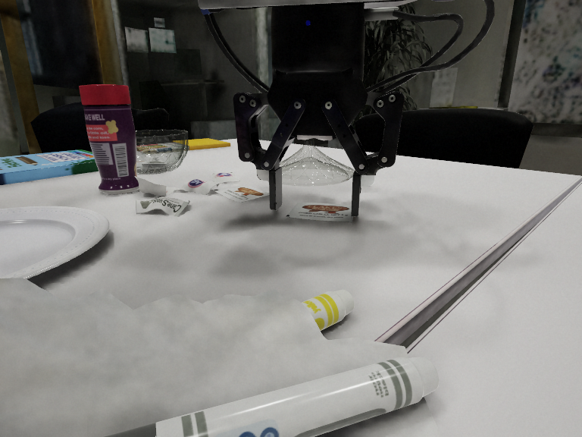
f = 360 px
What's the camera's distance to pixel [34, 199], in millimeters? Reply in plain English. Answer: Pixel [34, 199] sits 411 millimeters from the camera.
What's the camera's distance to pixel [386, 177], in millimeters? Reply in plain English. Answer: Pixel [386, 177] sits 493 millimeters from the camera.
What's the camera's distance to pixel [58, 234], in millimeters? Reply in plain English. Answer: Pixel [58, 234] sits 297 millimeters from the camera.
What's the camera's distance to pixel [339, 26], in millimeters? Reply in plain English. Answer: Pixel [339, 26] sits 259 millimeters from the camera.
What's the camera's distance to pixel [171, 428], in millimeters? Reply in plain English. Answer: Pixel [171, 428] sits 96 millimeters from the camera.
What's the camera's distance to pixel [48, 286], in millimeters? Reply in plain English. Answer: Pixel [48, 286] sits 217 millimeters from the camera.
Distance of pixel [362, 36] from camera < 400 millimeters? True or false? Answer: True.
How far is pixel [34, 199] located from pixel [171, 428], in millimeters? Reply in plain English. Answer: Going straight from pixel [34, 199] to pixel [171, 428] covers 415 millimeters.
